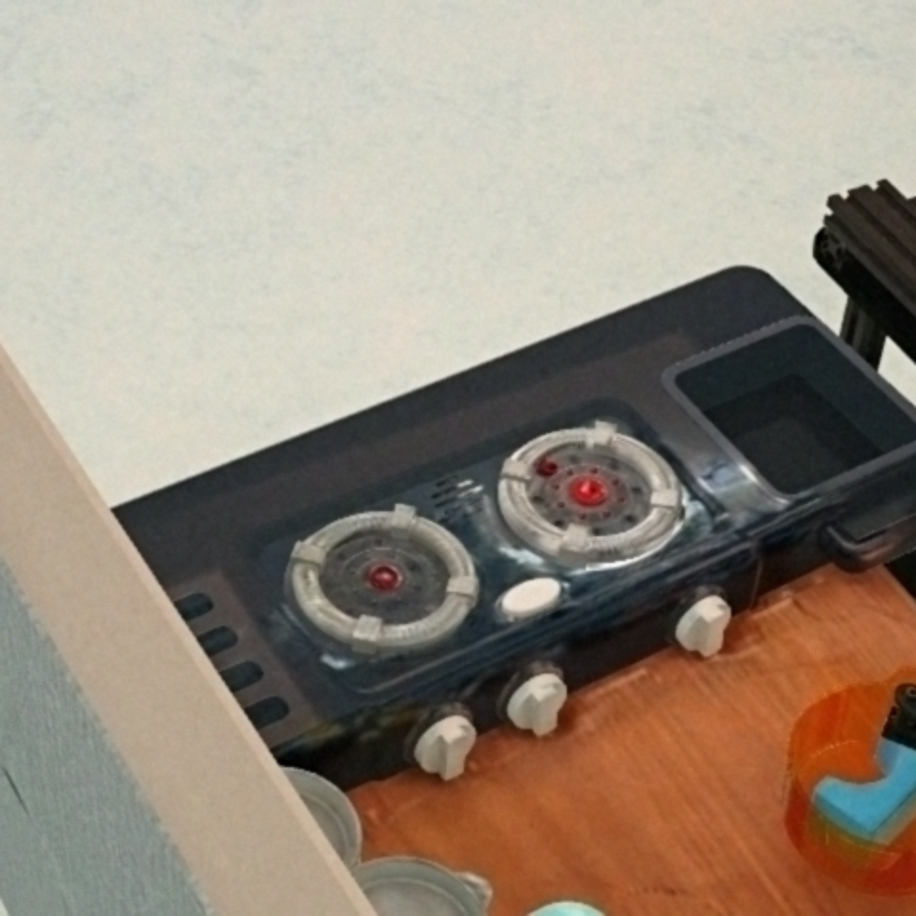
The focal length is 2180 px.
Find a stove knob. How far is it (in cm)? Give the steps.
Position in the image: (533, 712)
Endpoints: (518, 726), (562, 682)
Size in the image = √((562 − 518)² + (726 − 682)²) = 62 px
Real size ≈ 2.9 cm
Depth = focal length × real size / size in the image = 2180 × 2.9 / 62 = 102.0 cm
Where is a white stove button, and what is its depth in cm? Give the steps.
Position in the image: (544, 590)
Endpoints: (501, 607), (560, 587)
Size in the image = √((560 − 501)² + (607 − 587)²) = 62 px
Real size ≈ 3.0 cm
Depth = focal length × real size / size in the image = 2180 × 3.0 / 62 = 105.5 cm
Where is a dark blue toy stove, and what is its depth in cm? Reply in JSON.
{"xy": [334, 638], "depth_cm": 96.9}
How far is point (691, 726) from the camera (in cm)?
100.0
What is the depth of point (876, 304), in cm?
120.2
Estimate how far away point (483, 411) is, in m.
1.080
